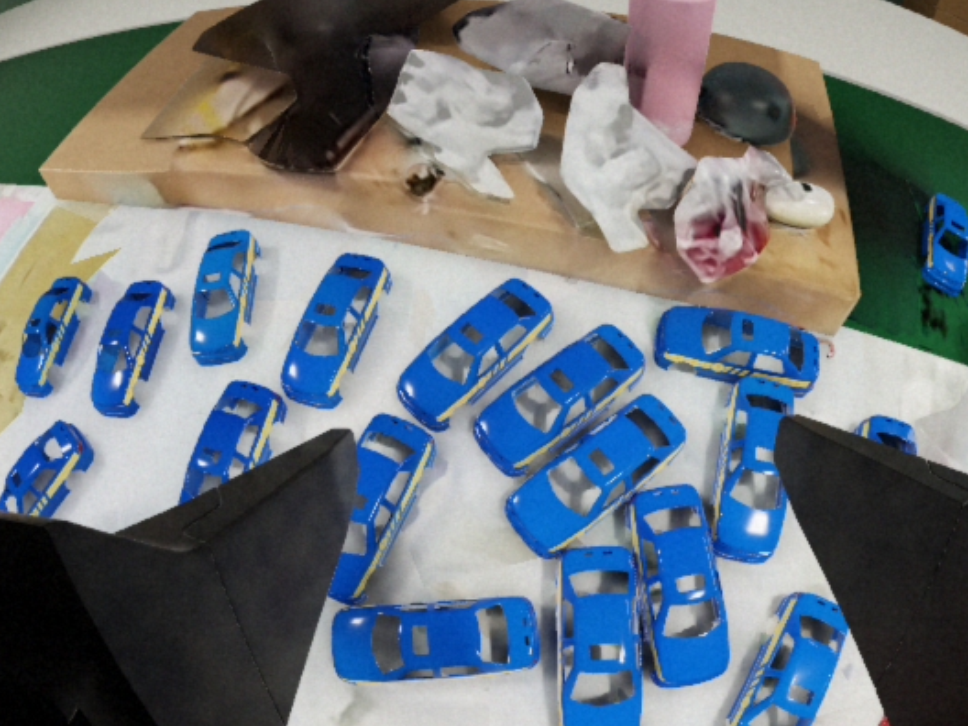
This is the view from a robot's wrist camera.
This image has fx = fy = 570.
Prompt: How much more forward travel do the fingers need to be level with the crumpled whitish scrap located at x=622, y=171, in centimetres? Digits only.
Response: 32

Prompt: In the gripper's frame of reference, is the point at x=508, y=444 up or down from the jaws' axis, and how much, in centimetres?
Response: down: 13

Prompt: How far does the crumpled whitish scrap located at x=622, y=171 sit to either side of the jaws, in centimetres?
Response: right: 7

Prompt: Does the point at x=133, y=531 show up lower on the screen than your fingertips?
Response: yes

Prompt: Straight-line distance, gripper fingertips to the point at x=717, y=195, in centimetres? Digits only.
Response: 32

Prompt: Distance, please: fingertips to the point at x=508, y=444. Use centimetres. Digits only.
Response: 27

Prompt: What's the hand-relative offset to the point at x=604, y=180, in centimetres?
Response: right: 6, up: 4, forward: 32

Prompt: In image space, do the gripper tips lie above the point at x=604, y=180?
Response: no

